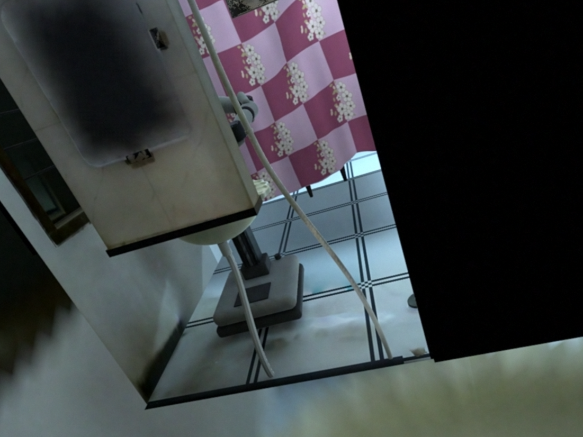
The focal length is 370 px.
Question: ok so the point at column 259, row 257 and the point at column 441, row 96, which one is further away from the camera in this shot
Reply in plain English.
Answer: The point at column 259, row 257, it's more distant.

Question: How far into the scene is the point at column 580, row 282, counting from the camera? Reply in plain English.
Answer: Approximately 1.28 m.

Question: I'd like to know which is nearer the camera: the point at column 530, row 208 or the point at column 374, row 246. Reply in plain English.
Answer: The point at column 530, row 208 is nearer the lens.

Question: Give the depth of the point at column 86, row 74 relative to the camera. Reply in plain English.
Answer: 1.08 m.

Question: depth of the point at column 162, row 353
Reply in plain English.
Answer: Estimated at 2.07 m.

